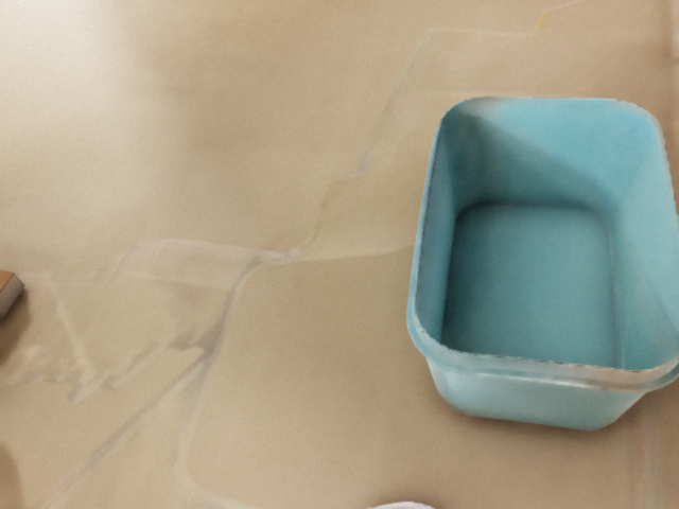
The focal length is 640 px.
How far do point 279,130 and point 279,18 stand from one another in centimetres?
12.2

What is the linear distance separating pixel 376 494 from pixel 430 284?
86 mm

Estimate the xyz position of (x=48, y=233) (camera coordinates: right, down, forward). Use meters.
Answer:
(-0.165, -0.012, 0.364)

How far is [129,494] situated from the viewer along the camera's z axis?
0.27m

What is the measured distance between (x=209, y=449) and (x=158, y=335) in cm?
6.7

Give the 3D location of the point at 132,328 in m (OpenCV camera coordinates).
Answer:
(-0.102, 0.036, 0.317)

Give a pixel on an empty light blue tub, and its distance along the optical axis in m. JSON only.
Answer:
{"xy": [551, 187], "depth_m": 0.316}

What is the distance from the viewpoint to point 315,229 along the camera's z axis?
0.34m

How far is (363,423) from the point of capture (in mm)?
272

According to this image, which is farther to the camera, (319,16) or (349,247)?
(319,16)

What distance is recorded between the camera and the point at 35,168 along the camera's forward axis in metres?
0.40

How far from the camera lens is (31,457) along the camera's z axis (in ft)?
0.93

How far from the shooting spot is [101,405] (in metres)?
0.29

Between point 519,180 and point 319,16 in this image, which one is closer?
point 519,180

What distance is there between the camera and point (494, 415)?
25.9cm

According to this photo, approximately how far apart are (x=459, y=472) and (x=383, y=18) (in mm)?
318

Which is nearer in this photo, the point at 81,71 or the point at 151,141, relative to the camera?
the point at 151,141

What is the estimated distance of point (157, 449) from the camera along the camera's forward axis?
0.28 meters
